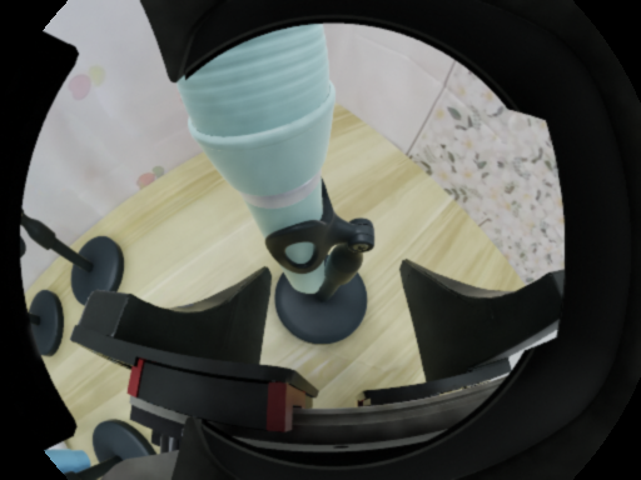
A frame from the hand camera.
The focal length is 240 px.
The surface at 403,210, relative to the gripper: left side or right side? right
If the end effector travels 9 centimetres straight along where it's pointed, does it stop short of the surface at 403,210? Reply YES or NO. YES
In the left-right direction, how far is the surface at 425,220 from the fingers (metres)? 0.165 metres right
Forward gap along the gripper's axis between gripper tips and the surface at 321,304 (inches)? 1.3 inches
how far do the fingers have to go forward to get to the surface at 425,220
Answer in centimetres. 17.9 centimetres
